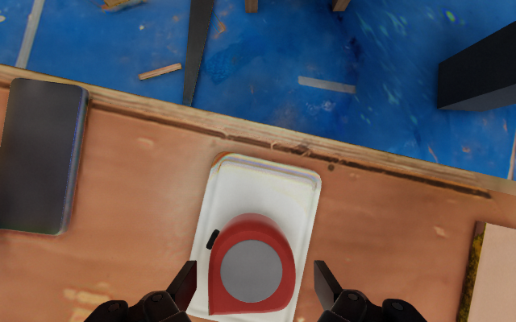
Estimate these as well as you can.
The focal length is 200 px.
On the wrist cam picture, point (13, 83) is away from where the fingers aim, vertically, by 163 mm up.
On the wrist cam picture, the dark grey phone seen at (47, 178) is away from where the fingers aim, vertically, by 65 mm up.
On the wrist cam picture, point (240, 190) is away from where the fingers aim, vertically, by 52 mm up.
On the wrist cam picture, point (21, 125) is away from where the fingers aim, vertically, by 119 mm up.
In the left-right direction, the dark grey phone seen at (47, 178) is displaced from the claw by 213 mm left.
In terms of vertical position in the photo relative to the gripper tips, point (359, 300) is further down.
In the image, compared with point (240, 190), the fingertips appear lower.
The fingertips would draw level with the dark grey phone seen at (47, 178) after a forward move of 43 mm.
